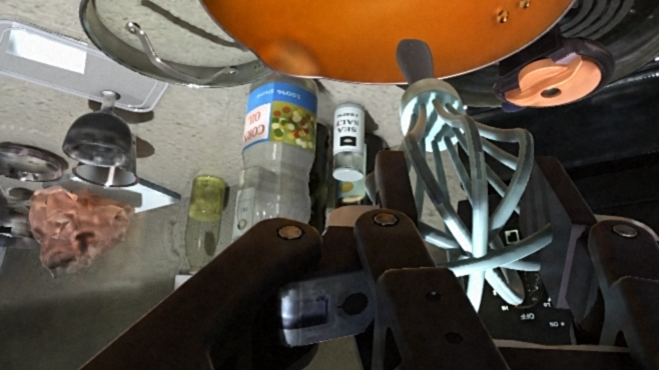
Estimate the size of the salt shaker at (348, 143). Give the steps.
True size ≈ 10.9 cm
Opposite edges: (348, 180), (349, 103)
Size in the image = √((349 − 348)² + (180 − 103)²) = 77 px
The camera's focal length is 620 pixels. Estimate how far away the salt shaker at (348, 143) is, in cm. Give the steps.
Depth = focal length × true size ÷ size in the image = 620 × 10.9 ÷ 77 = 87.8 cm
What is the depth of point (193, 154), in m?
1.07
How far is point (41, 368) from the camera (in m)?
1.35
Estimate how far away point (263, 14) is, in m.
0.44
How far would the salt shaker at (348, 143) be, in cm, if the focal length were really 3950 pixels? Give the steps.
Depth = focal length × true size ÷ size in the image = 3950 × 10.9 ÷ 77 = 559.2 cm
